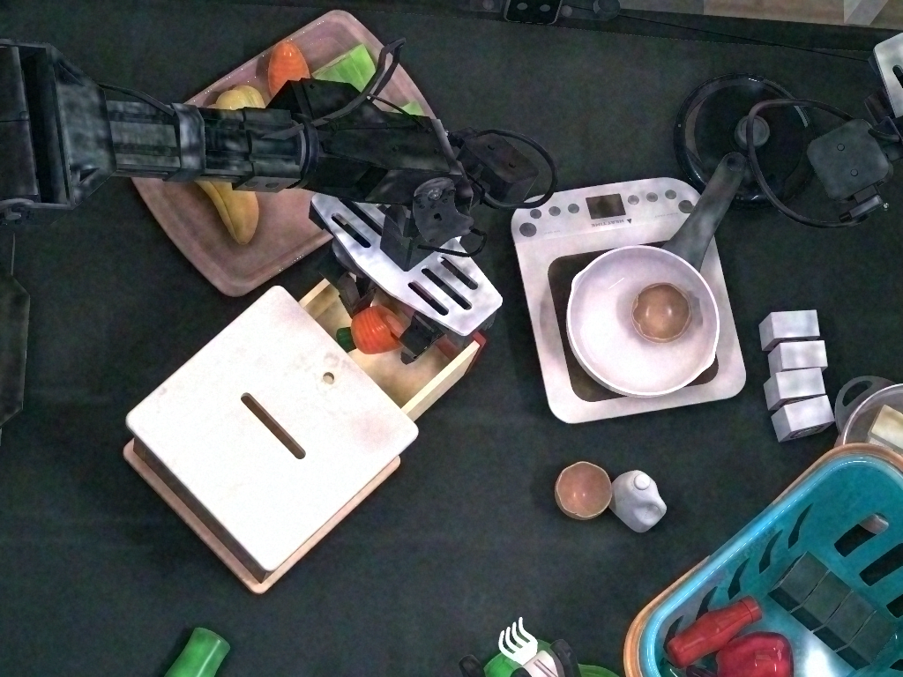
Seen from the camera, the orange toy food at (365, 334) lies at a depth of 1.73 metres.
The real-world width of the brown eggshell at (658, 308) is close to 0.05 metres.
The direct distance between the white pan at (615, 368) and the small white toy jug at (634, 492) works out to 0.10 metres.
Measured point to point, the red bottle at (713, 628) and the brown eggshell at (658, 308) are 0.24 metres apart.
